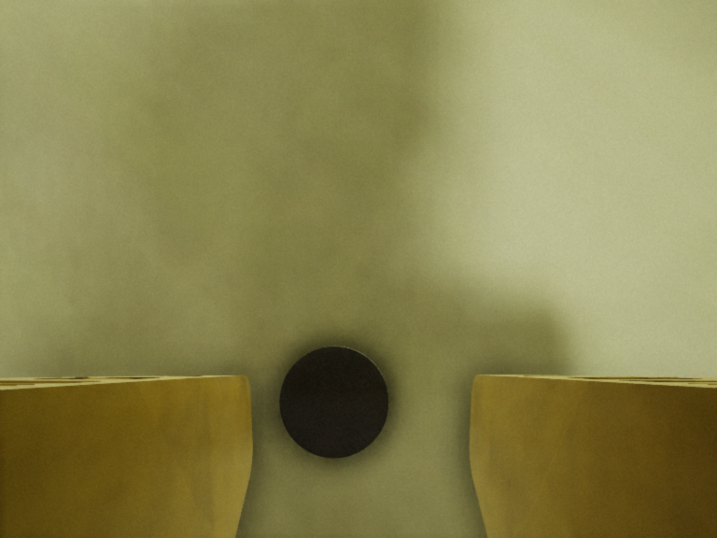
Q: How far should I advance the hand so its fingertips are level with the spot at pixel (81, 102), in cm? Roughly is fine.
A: Approx. 4 cm.
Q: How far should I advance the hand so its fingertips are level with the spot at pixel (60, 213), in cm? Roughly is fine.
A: Approx. 3 cm.
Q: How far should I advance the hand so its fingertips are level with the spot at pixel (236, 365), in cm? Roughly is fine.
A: Approx. 2 cm.
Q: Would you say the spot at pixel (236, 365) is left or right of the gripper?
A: Easy: left.
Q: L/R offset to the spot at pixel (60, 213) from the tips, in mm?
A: Around 57 mm to the left.
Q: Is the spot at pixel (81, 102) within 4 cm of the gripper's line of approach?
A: no
